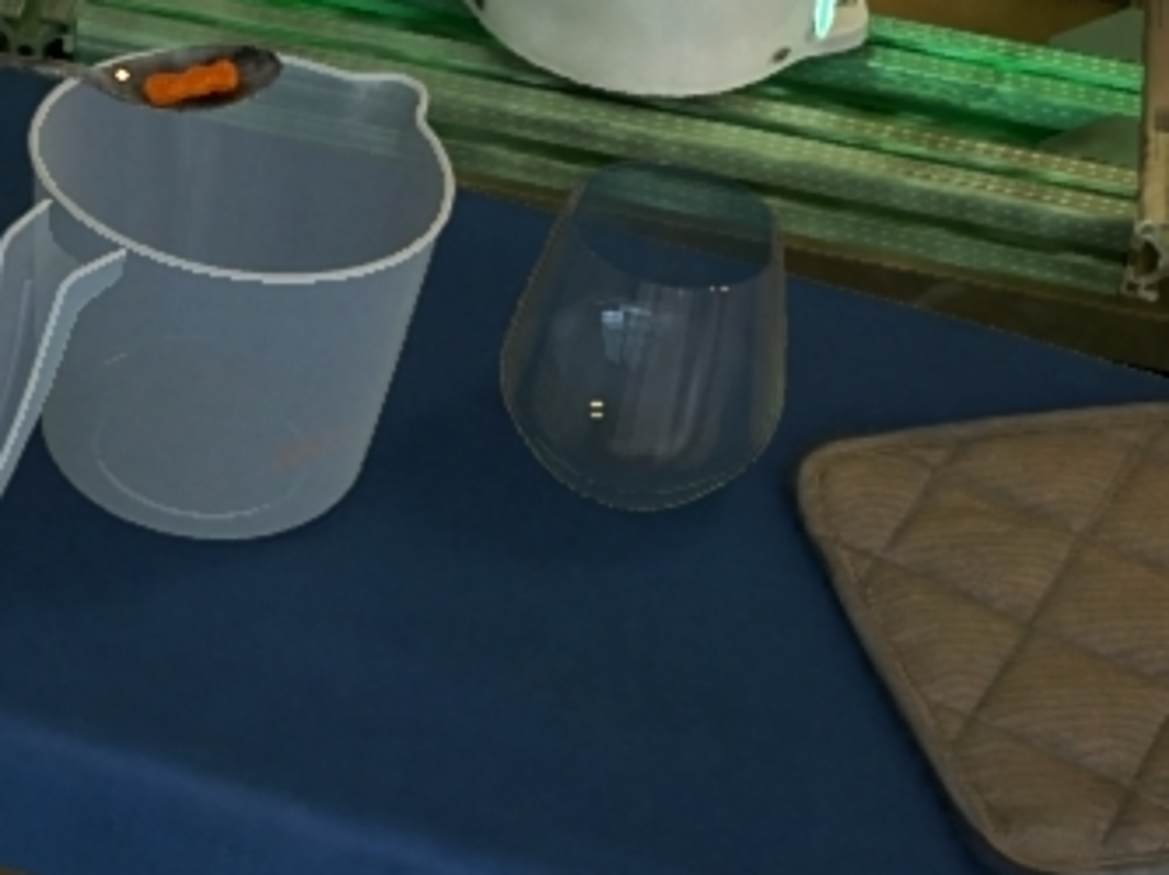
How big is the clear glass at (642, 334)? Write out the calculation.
Physical size ≈ 11.5 cm
Opposite edges: (642, 158), (642, 510)
Apparent size = 510 - 158 = 352 px
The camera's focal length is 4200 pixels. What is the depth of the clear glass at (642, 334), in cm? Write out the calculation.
Depth = focal length · physical size / apparent size = 4200 · 11.5 / 352 = 137.2 cm
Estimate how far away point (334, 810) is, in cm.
126.0
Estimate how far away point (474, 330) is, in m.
1.459
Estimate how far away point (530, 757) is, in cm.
128.7
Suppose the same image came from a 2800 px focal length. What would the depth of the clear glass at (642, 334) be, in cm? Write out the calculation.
Depth = focal length · physical size / apparent size = 2800 · 11.5 / 352 = 91.5 cm
